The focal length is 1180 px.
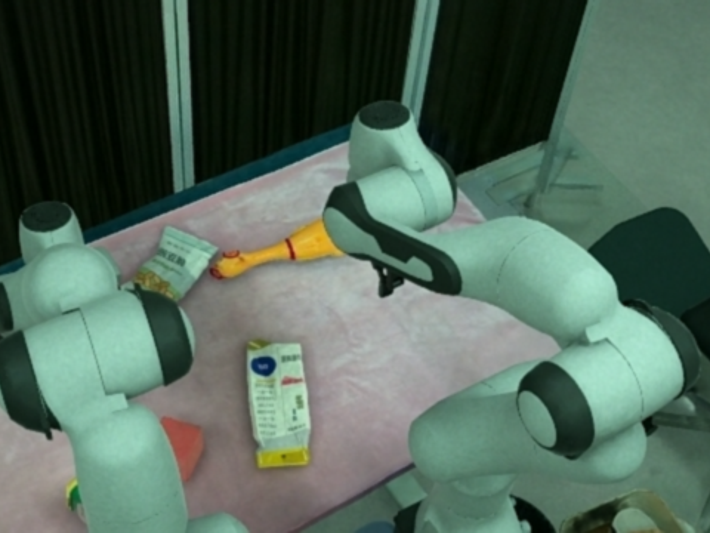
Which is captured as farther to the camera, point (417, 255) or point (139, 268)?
point (139, 268)

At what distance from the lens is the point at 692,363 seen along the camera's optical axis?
4.272 feet

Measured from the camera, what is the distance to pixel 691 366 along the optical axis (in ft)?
4.269

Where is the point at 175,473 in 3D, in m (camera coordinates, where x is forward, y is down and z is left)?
(1.294, 0.226, 0.196)

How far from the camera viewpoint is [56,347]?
123.6cm

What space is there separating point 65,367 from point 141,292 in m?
0.122

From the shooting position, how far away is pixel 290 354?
2032 millimetres

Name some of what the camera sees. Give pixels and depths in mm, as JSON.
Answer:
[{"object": "yellow rubber chicken", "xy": [309, 246], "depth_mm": 2161}]

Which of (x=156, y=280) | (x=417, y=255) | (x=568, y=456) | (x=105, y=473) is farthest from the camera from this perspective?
(x=156, y=280)

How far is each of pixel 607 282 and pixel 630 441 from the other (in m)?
0.195

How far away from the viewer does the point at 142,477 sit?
124.2 centimetres

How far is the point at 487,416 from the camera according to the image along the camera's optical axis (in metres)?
1.512

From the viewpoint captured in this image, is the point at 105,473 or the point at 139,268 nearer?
the point at 105,473

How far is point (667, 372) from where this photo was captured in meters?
1.285

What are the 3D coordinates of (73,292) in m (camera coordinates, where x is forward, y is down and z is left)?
(1.302, 0.028, 0.310)

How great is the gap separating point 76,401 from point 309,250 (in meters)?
0.962

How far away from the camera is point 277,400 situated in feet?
6.498

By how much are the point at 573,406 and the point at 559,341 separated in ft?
0.387
